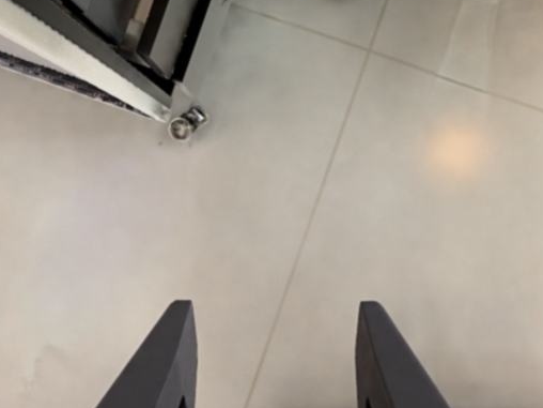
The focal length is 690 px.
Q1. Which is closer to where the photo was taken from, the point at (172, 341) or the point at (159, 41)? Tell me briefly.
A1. The point at (172, 341).

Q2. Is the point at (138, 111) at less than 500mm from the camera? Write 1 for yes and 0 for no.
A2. 0

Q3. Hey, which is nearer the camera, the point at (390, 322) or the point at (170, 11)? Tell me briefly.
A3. The point at (390, 322) is nearer.

